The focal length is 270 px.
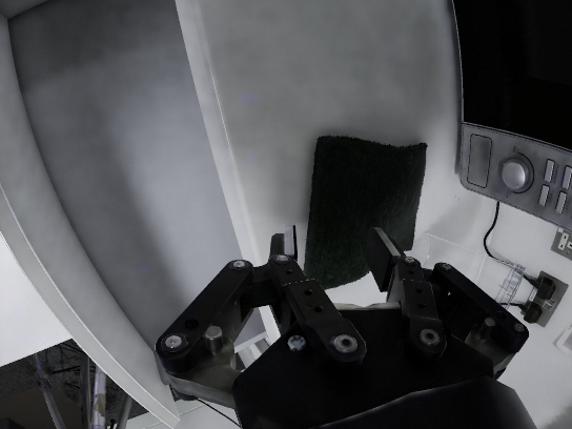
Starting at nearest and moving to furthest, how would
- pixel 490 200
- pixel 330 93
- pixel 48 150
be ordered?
pixel 330 93 → pixel 48 150 → pixel 490 200

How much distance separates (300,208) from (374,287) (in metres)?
0.156

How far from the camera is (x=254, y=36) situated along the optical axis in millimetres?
132

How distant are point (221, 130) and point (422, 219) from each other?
252 millimetres

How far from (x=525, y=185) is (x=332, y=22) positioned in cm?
25.1

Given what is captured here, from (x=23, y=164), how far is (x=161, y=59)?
7.46 inches

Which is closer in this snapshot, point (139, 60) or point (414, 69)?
point (414, 69)

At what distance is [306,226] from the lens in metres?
0.199

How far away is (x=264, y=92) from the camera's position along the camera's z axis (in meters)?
0.148

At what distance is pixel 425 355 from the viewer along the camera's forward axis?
0.204 ft

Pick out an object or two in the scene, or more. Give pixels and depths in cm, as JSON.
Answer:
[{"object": "dark green cloth", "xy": [354, 201], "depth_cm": 19.5}]

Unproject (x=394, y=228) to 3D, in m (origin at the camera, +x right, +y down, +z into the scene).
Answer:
(0.100, 0.013, 0.240)

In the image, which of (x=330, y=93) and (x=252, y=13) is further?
(x=330, y=93)

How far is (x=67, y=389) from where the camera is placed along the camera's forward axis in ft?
3.092

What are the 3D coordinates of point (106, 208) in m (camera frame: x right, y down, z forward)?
(-0.215, -0.008, 0.281)

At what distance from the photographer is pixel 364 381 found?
0.063m

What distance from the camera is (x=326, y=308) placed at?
82mm

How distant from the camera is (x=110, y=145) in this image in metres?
0.262
